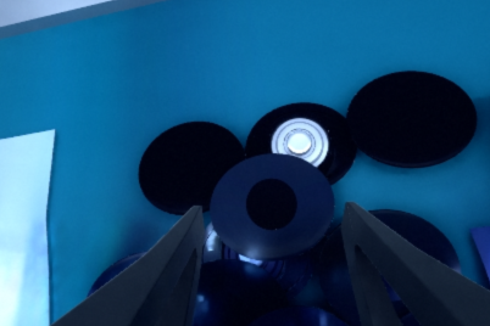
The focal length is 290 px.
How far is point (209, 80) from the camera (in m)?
0.245
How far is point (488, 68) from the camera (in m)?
0.209
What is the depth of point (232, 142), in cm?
20.9
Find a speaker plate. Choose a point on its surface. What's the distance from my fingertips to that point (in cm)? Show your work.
Where the fingertips would meet: pixel (272, 216), depth: about 10.9 cm
Speaker plate: pixel (274, 224), depth: about 18.3 cm
Ahead = object depth - fingertip depth = 18.3 - 10.9 = 7.4 cm
Right of the fingertips: about 0.6 cm
Down from the fingertips: about 2.6 cm
Distance = sqrt(ahead^2 + right^2 + down^2) = sqrt(7.4^2 + 0.6^2 + 2.6^2) = 7.9 cm
